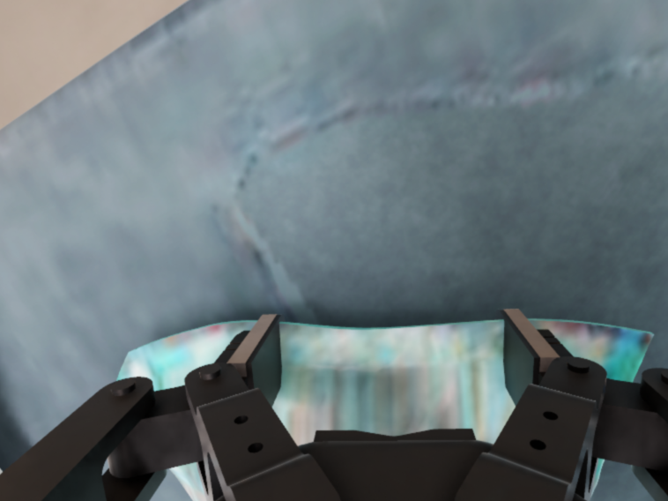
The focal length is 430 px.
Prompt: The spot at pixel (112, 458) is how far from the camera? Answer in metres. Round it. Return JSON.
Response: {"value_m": 0.10}

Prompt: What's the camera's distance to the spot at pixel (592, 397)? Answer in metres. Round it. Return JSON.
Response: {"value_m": 0.09}

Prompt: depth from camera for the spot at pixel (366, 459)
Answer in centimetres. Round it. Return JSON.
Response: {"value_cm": 8}

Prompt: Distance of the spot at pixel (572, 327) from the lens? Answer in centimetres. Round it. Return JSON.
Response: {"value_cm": 13}

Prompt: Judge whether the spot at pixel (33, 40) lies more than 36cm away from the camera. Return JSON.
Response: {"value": true}

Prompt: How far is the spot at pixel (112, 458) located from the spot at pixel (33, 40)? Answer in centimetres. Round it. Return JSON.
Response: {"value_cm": 104}

